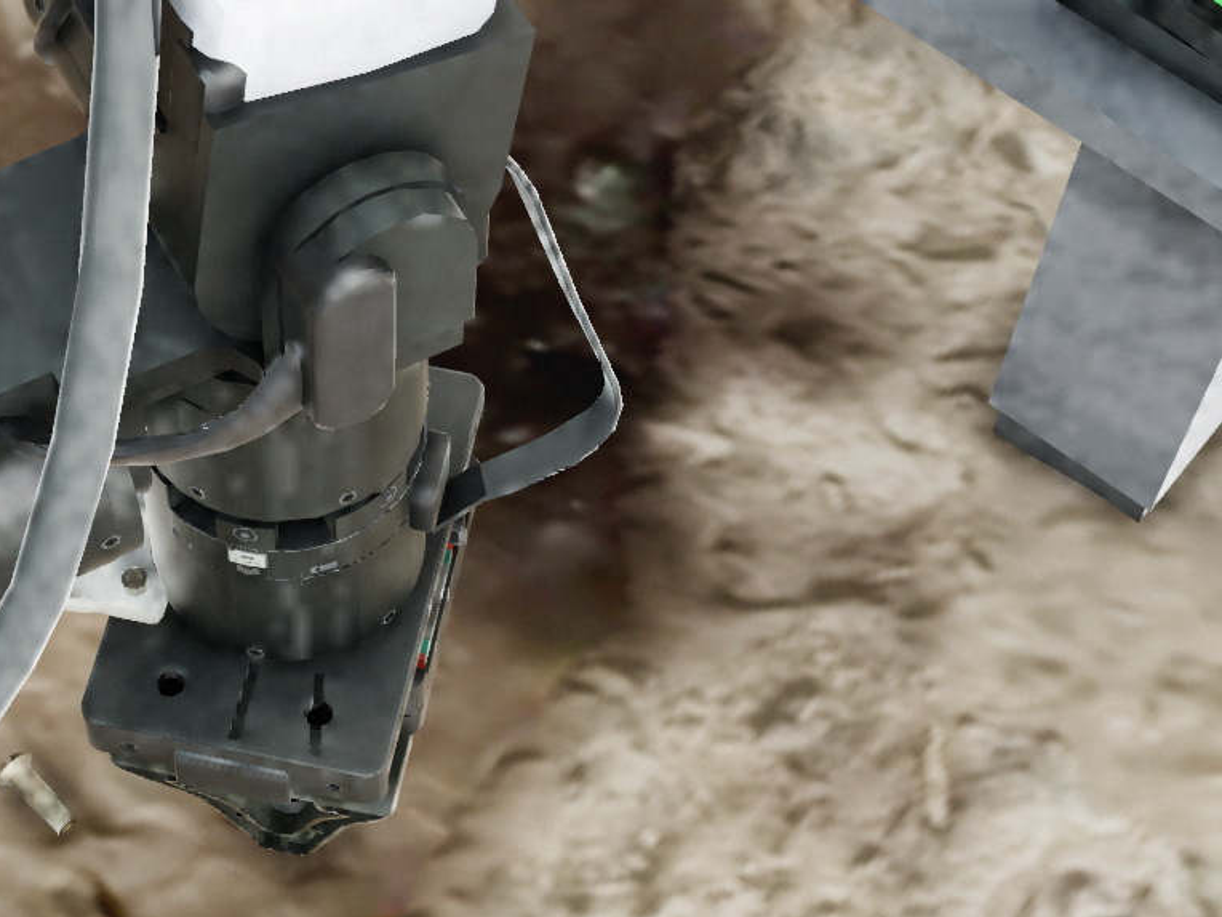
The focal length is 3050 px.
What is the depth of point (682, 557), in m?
0.78
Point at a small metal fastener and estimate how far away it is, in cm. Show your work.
Location: (64, 820)
Edge pixels: (9, 763), (60, 835)
Apparent size = sqrt((60 - 9)**2 + (835 - 763)**2) = 88 px
Actual size ~ 2.1 cm
Distance = focal length * actual size / apparent size = 3050 * 2.1 / 88 = 72.8 cm
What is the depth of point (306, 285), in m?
0.48
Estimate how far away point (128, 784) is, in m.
0.73
